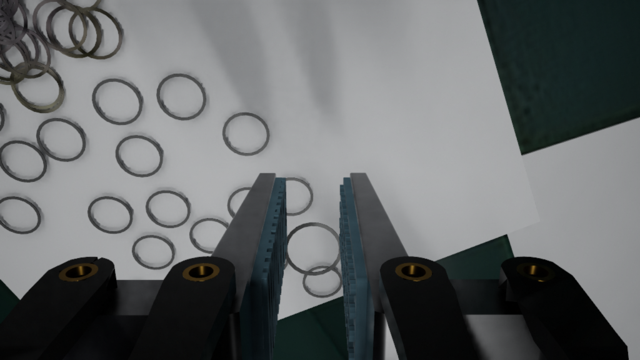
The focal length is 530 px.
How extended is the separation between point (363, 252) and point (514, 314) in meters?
0.03

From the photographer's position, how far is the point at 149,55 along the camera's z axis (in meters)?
0.19

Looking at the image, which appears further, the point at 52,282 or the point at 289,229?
the point at 289,229

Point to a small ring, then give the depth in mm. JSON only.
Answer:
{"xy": [336, 260], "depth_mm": 161}

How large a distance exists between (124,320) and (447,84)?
0.15 metres

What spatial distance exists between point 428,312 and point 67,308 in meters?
0.05

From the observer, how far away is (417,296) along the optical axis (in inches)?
3.13

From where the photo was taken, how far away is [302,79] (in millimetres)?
192

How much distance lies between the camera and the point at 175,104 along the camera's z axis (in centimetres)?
19.5

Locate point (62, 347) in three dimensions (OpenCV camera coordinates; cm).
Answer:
(-3.5, 2.3, 7.2)

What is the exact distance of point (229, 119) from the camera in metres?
0.20

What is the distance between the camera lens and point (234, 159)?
206mm

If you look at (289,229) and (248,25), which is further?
(289,229)

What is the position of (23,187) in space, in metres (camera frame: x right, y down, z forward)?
(-0.118, 0.003, 0.209)

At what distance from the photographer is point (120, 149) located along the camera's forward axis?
202mm

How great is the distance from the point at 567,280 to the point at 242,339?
54mm

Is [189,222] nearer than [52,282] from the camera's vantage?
No

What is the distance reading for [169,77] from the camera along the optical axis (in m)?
0.19
